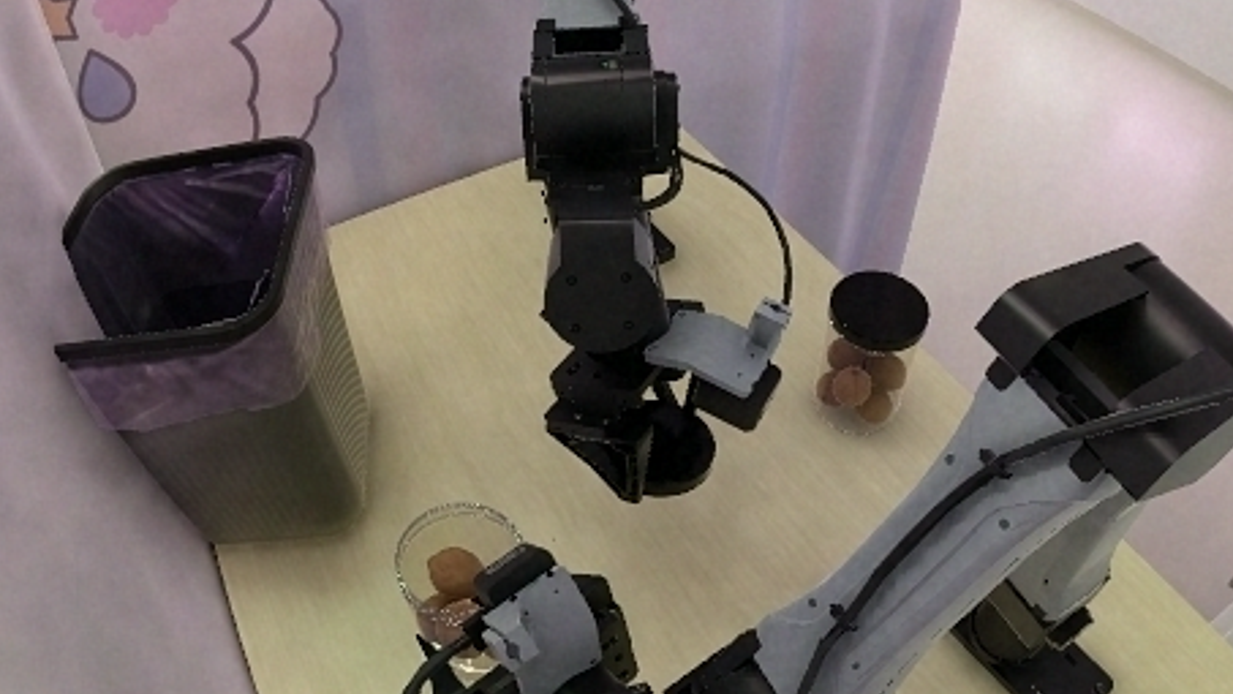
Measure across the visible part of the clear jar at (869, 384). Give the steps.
Actual span ≈ 8.0 cm
Endpoints: (817, 368), (902, 394)
Span in the image = √((902 - 817)² + (394 - 368)²) = 89 px
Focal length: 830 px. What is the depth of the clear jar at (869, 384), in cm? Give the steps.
Depth = focal length · actual span / span in the image = 830 · 8.0 / 89 = 74.6 cm
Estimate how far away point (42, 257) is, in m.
0.430
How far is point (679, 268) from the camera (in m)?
0.911
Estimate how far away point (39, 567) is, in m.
0.275
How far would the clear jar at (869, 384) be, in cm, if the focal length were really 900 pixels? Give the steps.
Depth = focal length · actual span / span in the image = 900 · 8.0 / 89 = 80.9 cm
